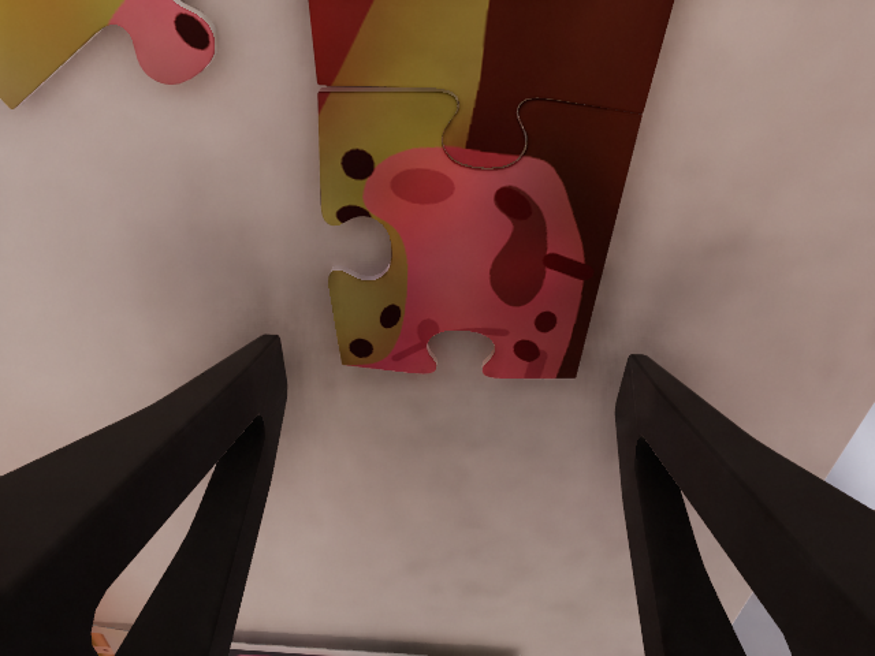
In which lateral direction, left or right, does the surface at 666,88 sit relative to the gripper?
Right
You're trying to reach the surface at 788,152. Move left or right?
Right
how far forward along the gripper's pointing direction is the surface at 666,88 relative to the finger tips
0.8 centimetres
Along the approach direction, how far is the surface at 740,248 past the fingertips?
0.8 centimetres
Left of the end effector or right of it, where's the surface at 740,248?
Right
